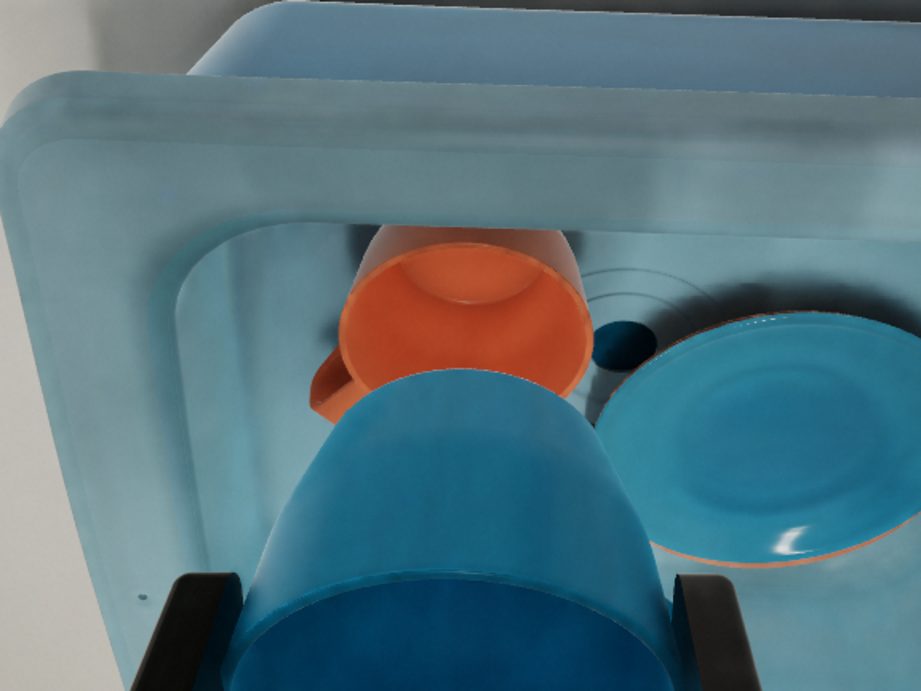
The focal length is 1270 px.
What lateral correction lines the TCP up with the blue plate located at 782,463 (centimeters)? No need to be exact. Maybe 8 cm right.
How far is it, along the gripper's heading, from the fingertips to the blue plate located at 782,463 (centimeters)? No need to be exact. Looks like 16 cm.
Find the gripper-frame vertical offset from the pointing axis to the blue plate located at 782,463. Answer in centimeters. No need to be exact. The gripper should go 8 cm down.
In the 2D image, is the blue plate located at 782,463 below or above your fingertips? The blue plate located at 782,463 appears above the fingertips in the 2D image.
